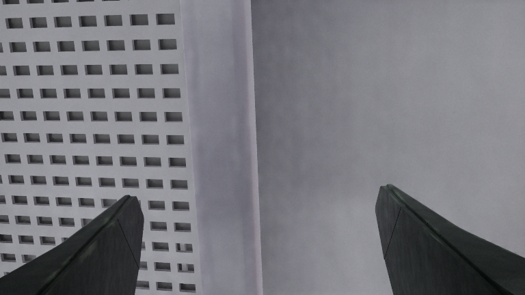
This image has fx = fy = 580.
Prompt: gap between jaw tips and the white plastic basket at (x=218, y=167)? Report lengths in cm. Answer in a sentence.
Response: Distance from the claw tips to the white plastic basket is estimated at 2.2 centimeters.

Prompt: Give the depth of pixel (x=451, y=183) relative to the camera. Report lengths in cm. Answer in a sentence.
Response: In camera coordinates, pixel (x=451, y=183) has a depth of 26.1 centimeters.

Prompt: I'm aiming for pixel (x=471, y=178): left or right from here? Answer in a sentence.
Response: To line up with pixel (x=471, y=178), the gripper must shift right.

Prompt: How far am I from pixel (x=482, y=73), measured at the fingertips? Report lengths in cm. Answer in a sentence.
Response: The gap from the gripper tips to pixel (x=482, y=73) is around 14.7 centimeters.

Prompt: What lateral correction lines the TCP up with pixel (x=451, y=183)? Report lengths in cm. Answer in a sentence.
Response: Taken left-right from the claw, pixel (x=451, y=183) is located 9.0 centimeters right.

